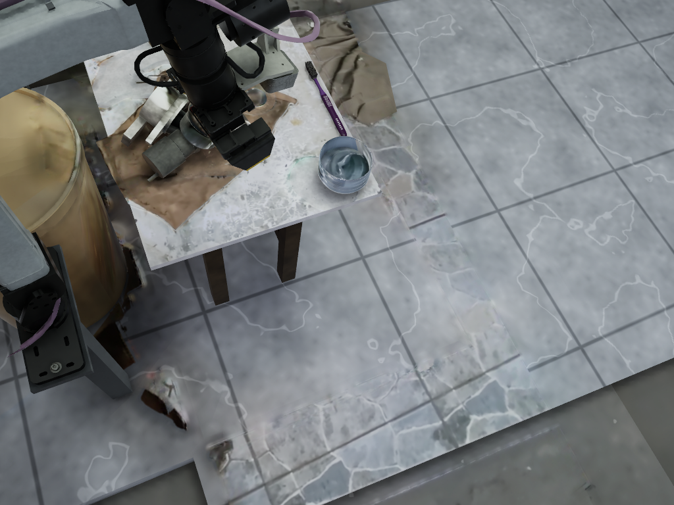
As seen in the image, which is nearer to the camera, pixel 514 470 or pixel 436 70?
pixel 514 470

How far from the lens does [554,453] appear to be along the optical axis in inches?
52.90

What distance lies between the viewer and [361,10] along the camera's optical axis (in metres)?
1.84

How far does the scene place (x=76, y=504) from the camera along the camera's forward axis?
1.12 m

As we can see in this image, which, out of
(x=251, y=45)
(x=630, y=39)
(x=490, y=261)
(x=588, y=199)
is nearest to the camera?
(x=251, y=45)

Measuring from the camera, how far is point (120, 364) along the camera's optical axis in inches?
49.41

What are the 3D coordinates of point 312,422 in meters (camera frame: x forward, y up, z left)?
(1.250, -0.381, 0.054)

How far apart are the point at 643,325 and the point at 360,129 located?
0.93 m

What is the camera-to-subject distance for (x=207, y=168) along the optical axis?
955 mm

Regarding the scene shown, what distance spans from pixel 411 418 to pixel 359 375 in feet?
0.50

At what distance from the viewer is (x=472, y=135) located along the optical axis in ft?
5.48

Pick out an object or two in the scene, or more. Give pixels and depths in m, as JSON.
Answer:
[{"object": "dark grey solenoid", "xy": [160, 162], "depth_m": 0.899}, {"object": "purple toothbrush", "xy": [331, 109], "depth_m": 1.035}, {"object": "round translucent container", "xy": [351, 162], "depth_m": 0.963}]

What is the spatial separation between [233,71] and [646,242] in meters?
1.38

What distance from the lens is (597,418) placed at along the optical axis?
1394 mm

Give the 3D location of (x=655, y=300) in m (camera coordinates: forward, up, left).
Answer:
(1.493, -0.129, -0.851)

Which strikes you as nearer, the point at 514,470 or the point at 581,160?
the point at 514,470

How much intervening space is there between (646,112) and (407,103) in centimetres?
79.0

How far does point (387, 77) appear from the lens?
5.651 ft
